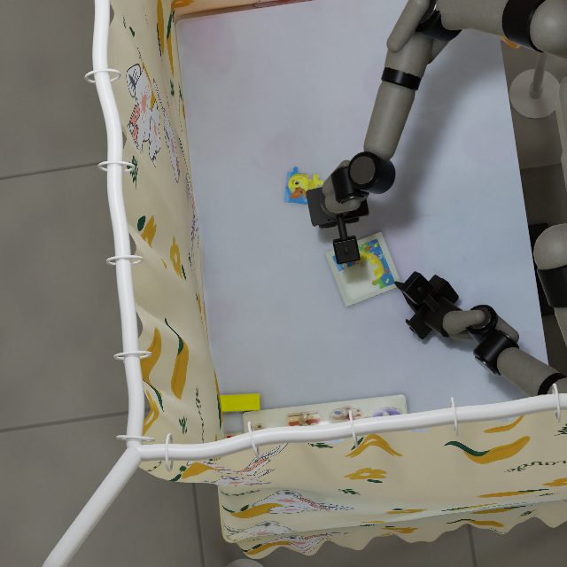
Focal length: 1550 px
Input: Work out how far the spot at pixel (50, 317) is from the camera's viewpoint.
A) 191 centimetres
B) 686 centimetres
C) 1302 centimetres
D) 362 centimetres
Output: D)
Input: Depth to the duck puzzle board at (353, 282), please.
A) 281 centimetres
B) 180 centimetres
C) 73 centimetres
D) 115 centimetres
Output: A)
Input: Measure the duck puzzle board at (353, 282) to the yellow block at (237, 400), straight line.
A) 48 centimetres
B) 30 centimetres
Output: B)
Input: What's the distance from my viewpoint to the yellow block at (237, 400)?
A) 277 centimetres
B) 163 centimetres
Output: A)
Input: Is it the spot at pixel (301, 278) or the spot at pixel (174, 507) that's closer to the camera?
A) the spot at pixel (301, 278)
B) the spot at pixel (174, 507)
Output: A)
Input: Say whether the spot at pixel (286, 177) is located less than 120 centimetres from the camera that shot this.
A) No
B) Yes
Output: A)
Input: From this vantage point, how far off is the spot at pixel (510, 254)?
A) 279 centimetres
B) 131 centimetres
C) 595 centimetres
Output: A)
Input: Depth estimate for the spot at pixel (276, 77), please.
A) 136 centimetres
B) 290 centimetres
Output: B)
